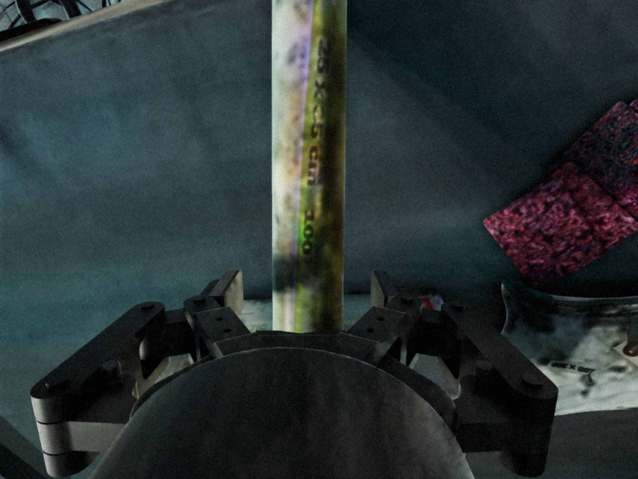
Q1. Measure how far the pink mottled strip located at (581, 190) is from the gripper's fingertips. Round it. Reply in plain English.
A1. 8 in.

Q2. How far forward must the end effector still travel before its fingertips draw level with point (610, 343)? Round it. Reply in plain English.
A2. 3 in in the pointing direction.

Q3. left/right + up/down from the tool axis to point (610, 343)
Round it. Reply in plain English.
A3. Approximately 9 in right and 3 in down.

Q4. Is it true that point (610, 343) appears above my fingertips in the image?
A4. No.

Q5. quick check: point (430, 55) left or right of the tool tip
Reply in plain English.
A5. Confirmed: right.

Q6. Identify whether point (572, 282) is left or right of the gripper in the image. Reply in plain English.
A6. Right.

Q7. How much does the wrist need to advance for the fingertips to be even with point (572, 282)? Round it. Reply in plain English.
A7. Something like 4 in.

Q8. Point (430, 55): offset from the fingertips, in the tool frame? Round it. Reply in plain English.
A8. You'd move 3 in right, 5 in up and 2 in forward.

